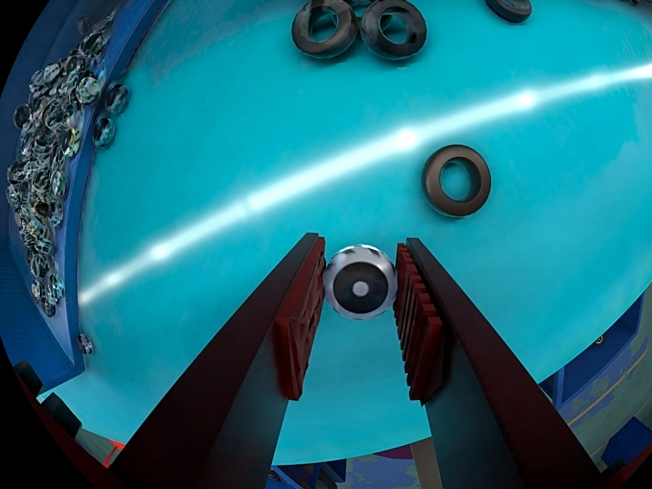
1. In this image, is the black rubber tyre located at (479, 173) less than 20cm from the tips of the fingers?
Yes
